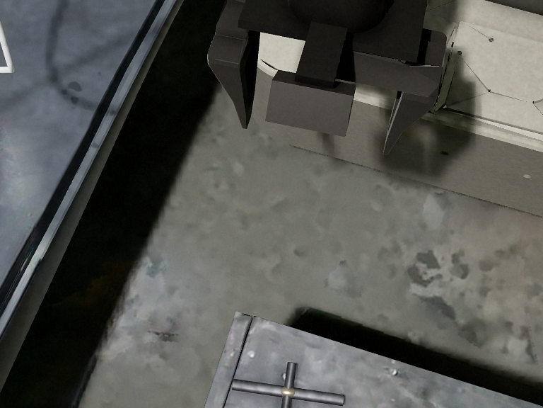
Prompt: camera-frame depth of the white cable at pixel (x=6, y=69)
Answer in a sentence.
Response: From the lens, the white cable at pixel (x=6, y=69) is about 58.5 centimetres away.

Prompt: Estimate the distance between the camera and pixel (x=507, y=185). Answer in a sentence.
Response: The camera depth at pixel (x=507, y=185) is 104.0 centimetres.

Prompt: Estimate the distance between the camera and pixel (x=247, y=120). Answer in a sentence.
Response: The range from the camera to pixel (x=247, y=120) is 68.2 centimetres.

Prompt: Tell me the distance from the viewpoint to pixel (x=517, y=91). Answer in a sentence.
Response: As far as I can tell, pixel (x=517, y=91) is 93.9 centimetres from the camera.

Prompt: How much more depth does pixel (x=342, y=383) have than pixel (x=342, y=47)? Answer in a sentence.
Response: Relative to pixel (x=342, y=47), pixel (x=342, y=383) is further back by 22.8 centimetres.

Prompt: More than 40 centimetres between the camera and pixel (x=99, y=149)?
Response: Yes.

